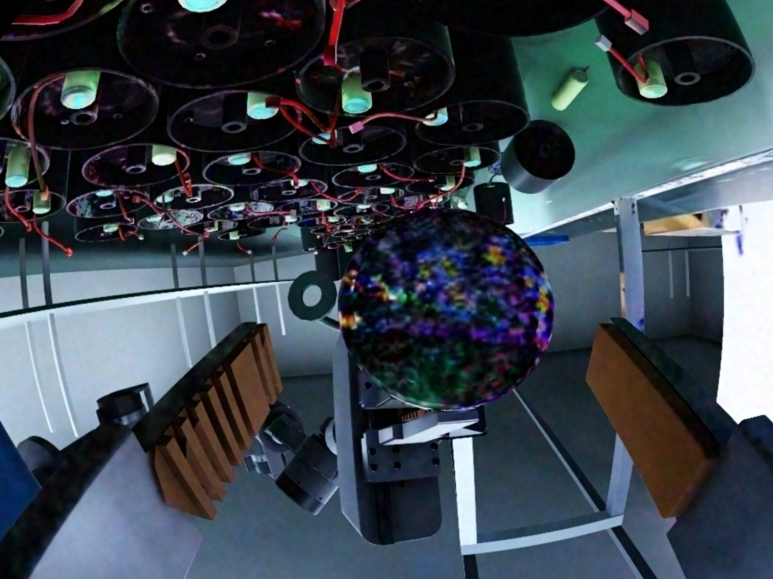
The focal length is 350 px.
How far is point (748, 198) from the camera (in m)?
0.655
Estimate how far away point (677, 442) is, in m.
0.038
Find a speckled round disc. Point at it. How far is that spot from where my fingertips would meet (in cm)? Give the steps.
Where the fingertips would meet: pixel (434, 354), depth ≈ 7.0 cm
Speckled round disc: pixel (438, 312), depth ≈ 11.3 cm
Ahead = object depth - fingertip depth = 11.3 - 7.0 = 4.3 cm
Right of the fingertips ≈ 0.3 cm
Down from the fingertips ≈ -1.1 cm
Total distance = √(ahead² + right² + down²) = √(4.3² + 0.3² + (-1.1)²) = 4.4 cm
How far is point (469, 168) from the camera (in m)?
0.303
